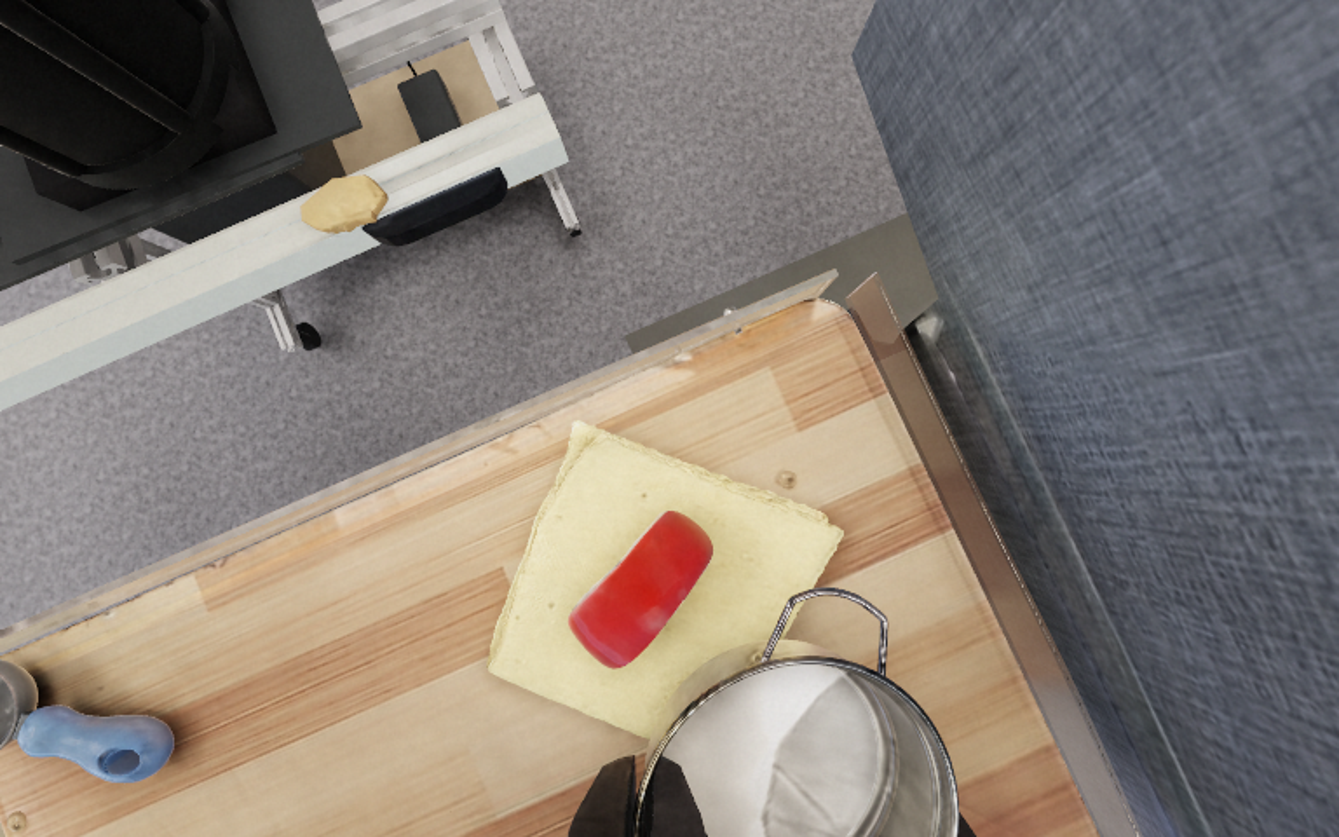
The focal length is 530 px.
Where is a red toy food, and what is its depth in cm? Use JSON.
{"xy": [633, 585], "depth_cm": 17.9}
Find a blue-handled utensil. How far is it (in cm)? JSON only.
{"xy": [143, 747], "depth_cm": 20.1}
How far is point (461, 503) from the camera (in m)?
0.22
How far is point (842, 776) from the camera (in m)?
0.18
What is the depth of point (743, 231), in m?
0.84
